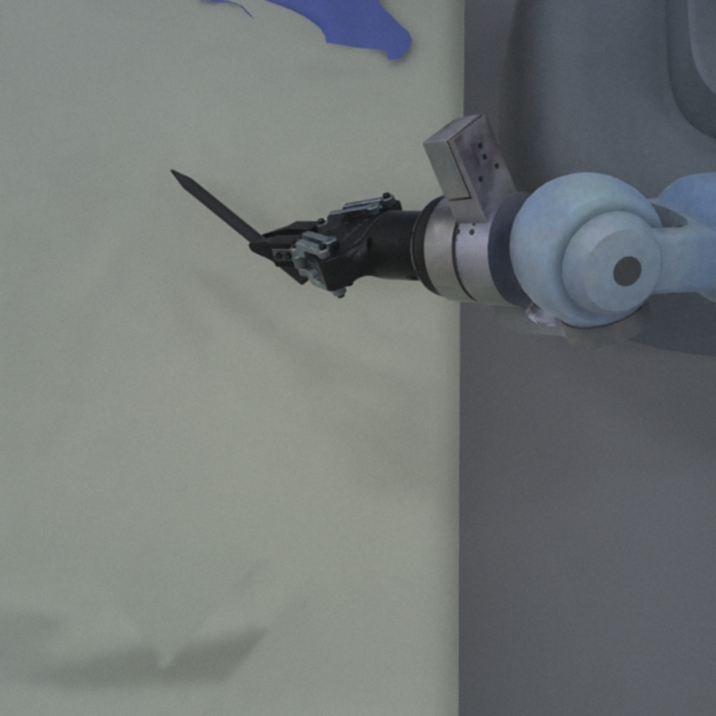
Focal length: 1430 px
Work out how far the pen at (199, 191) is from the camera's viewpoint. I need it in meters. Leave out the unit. 1.11
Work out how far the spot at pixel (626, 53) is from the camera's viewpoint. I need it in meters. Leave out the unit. 1.54
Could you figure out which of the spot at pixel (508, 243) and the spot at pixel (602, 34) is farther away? spot at pixel (602, 34)
